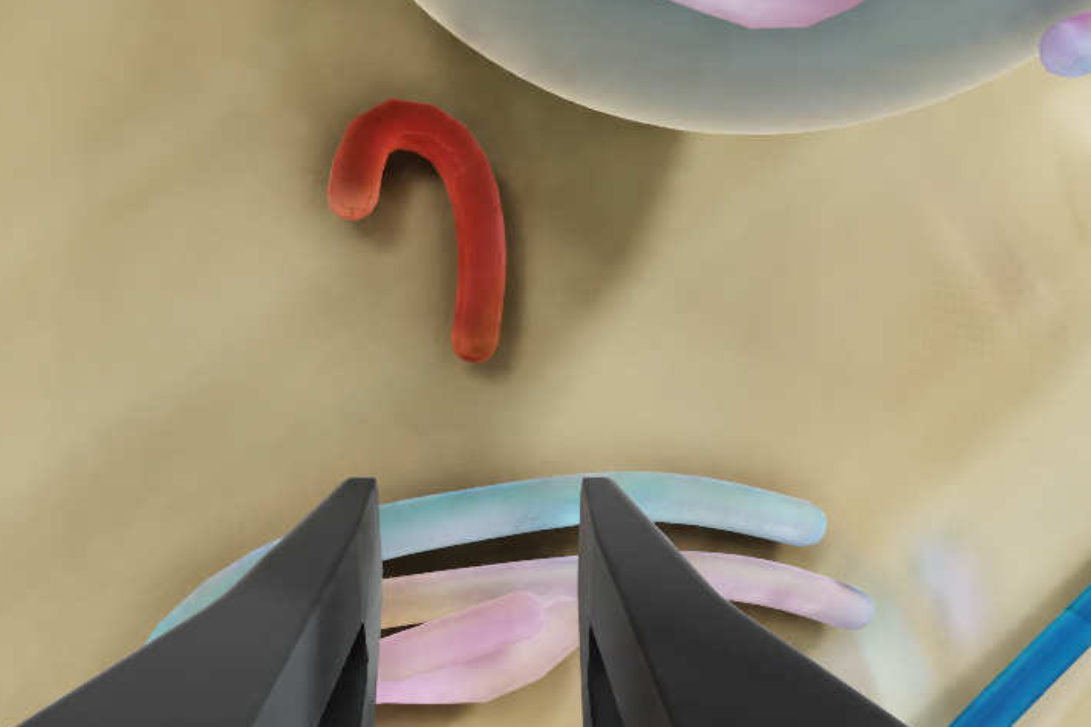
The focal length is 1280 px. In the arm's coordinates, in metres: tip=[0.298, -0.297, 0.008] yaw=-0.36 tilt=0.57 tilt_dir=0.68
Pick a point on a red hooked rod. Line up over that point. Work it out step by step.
Red hooked rod: pixel (351, 190)
Spot straight below the gripper: (382, 465)
Offset right in the image ≈ -0.006 m
Offset up in the image ≈ 0.035 m
Image right, in the arm's axes = (cos(yaw), sin(yaw)) = (cos(-0.36), sin(-0.36)) = (0.936, -0.352)
Image up, in the arm's axes = (-sin(yaw), cos(yaw)) = (0.352, 0.936)
Move = offset right × image right + offset up × image up = -0.006 × (0.936, -0.352) + 0.035 × (0.352, 0.936) = (0.007, 0.035) m
New position = tip + move = (0.298, -0.297) + (0.007, 0.035) = (0.305, -0.262) m
Length of the move = √(0.007² + 0.035²) = 0.036 m
Lined up to begin with (within 0.02 m)? 0.036 ≥ 0.02, so no
